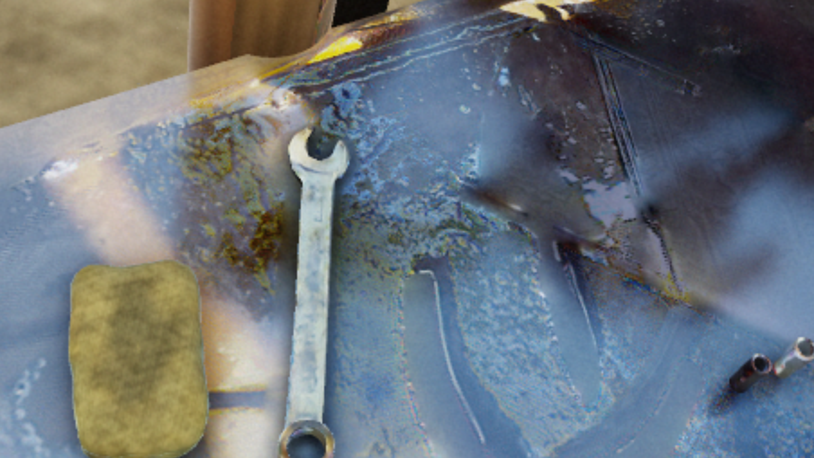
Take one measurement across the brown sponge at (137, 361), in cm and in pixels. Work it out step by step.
Physical span ≈ 6.4 cm
Edges: (70, 367), (203, 356)
Apparent span = √((203 − 70)² + (367 − 356)²) = 133 px
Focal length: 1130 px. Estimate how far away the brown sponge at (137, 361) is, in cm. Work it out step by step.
Depth = focal length × physical span ÷ apparent span = 1130 × 6.4 ÷ 133 = 54.4 cm
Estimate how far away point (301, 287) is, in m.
0.62
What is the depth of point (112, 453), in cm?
54.4
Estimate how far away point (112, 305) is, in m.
0.58
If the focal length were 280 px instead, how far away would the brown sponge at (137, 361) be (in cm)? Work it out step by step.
Depth = focal length × physical span ÷ apparent span = 280 × 6.4 ÷ 133 = 13.5 cm
